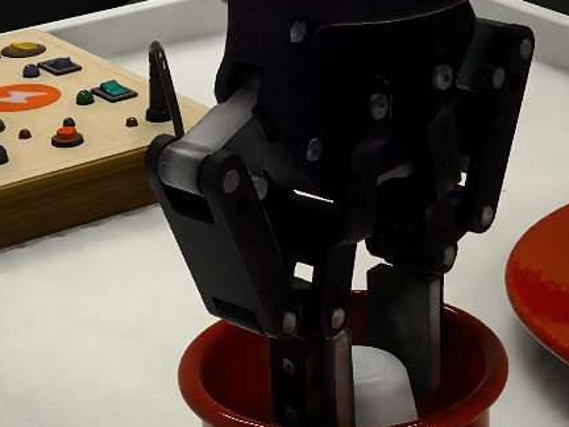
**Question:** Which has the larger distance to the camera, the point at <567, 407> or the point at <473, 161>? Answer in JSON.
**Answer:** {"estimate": "point at <567, 407>"}

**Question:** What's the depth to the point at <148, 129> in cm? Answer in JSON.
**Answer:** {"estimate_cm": 86.6}

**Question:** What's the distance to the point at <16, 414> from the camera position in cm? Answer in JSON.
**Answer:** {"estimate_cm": 63.3}

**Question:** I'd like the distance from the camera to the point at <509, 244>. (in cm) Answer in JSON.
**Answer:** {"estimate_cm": 80.7}

